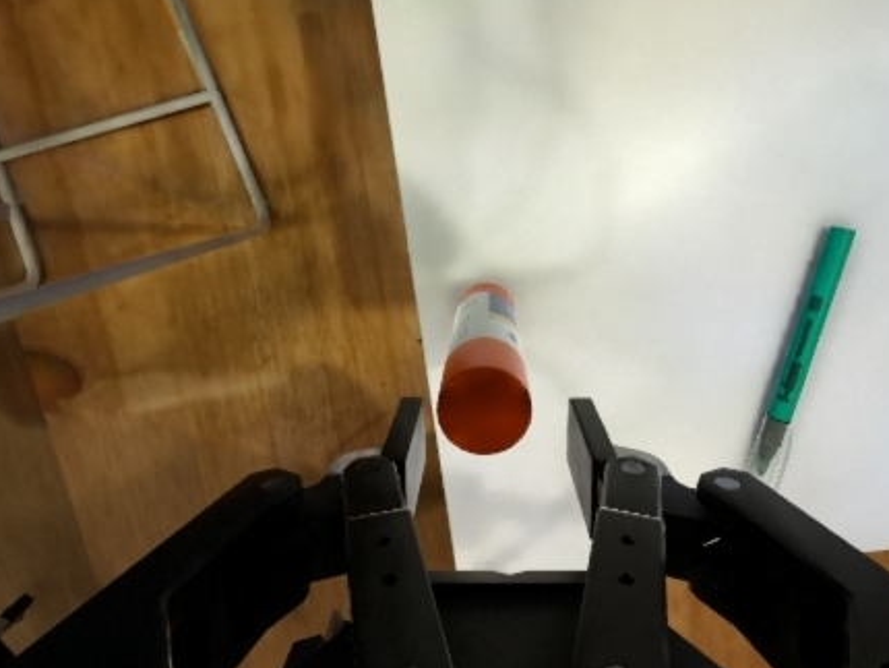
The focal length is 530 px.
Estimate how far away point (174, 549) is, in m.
0.093
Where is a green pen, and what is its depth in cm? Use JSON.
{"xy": [828, 257], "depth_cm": 23.7}
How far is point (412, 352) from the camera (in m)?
1.032
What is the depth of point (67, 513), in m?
1.111
